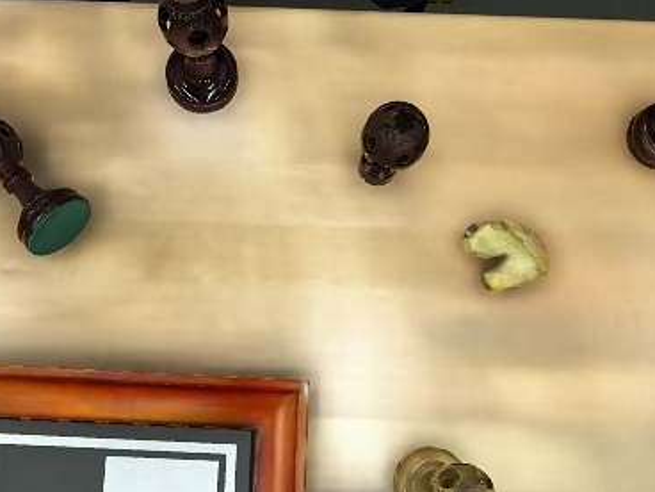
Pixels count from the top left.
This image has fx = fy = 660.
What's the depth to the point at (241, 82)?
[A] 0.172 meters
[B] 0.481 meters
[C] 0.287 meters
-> C
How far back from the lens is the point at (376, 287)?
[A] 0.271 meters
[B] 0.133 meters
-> A
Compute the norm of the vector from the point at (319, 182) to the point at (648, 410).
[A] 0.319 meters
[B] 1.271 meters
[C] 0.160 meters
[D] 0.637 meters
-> C
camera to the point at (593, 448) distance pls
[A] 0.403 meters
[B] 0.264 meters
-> B
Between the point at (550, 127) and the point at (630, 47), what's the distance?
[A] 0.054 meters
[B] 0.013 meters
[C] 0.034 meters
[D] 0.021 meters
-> A
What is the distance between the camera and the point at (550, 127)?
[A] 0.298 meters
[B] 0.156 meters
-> A
